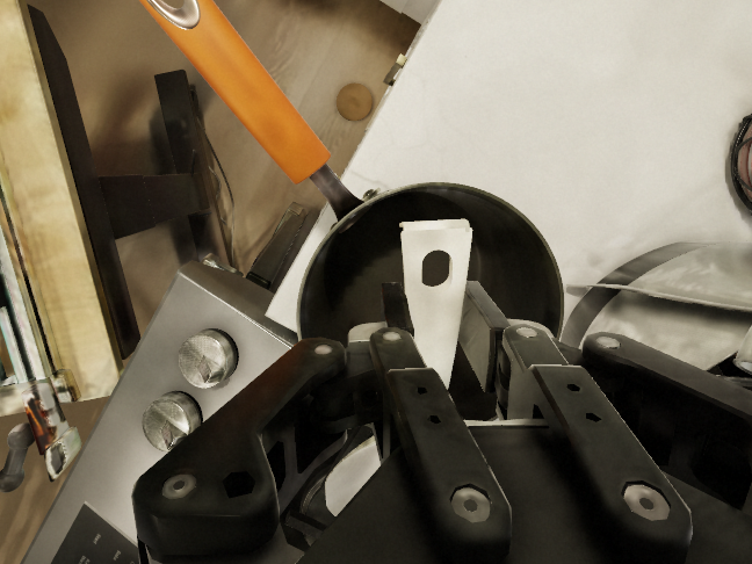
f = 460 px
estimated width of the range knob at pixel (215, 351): 0.051 m
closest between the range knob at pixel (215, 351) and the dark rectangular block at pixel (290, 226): the range knob
